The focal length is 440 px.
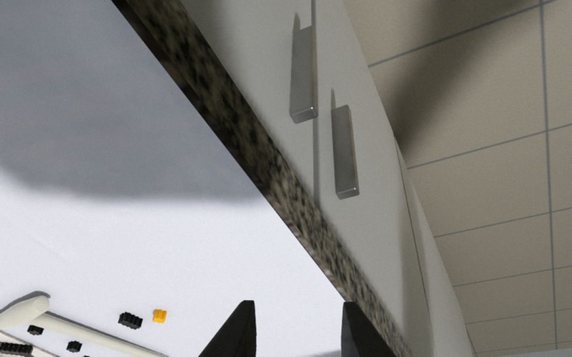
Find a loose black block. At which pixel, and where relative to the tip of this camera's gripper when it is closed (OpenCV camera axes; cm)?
(132, 322), offset (-9.7, 5.3, 16.0)

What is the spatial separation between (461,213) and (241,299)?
1402 mm

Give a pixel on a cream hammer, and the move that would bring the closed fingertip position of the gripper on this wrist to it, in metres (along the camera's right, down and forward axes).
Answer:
(9,317), offset (-0.164, 0.046, 0.148)

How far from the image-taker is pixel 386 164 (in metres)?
0.807

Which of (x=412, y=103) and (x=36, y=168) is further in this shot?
(x=412, y=103)

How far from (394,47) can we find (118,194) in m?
0.971

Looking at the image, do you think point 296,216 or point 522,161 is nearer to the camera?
point 296,216

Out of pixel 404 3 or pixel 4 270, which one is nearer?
pixel 4 270

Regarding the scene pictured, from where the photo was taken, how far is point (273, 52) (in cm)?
33.9

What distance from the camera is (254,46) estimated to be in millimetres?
302

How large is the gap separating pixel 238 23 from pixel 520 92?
3.476 ft

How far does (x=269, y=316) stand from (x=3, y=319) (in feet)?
0.522

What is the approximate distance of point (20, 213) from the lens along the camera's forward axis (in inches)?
7.77

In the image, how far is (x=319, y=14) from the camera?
578 millimetres

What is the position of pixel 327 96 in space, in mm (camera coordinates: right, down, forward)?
(45, -89, 480)

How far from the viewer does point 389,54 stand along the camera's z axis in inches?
41.59

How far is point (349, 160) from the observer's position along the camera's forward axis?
0.415 m

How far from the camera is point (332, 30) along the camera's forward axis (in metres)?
0.638

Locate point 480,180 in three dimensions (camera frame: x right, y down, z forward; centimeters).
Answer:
(61.1, 0.6, 137.7)
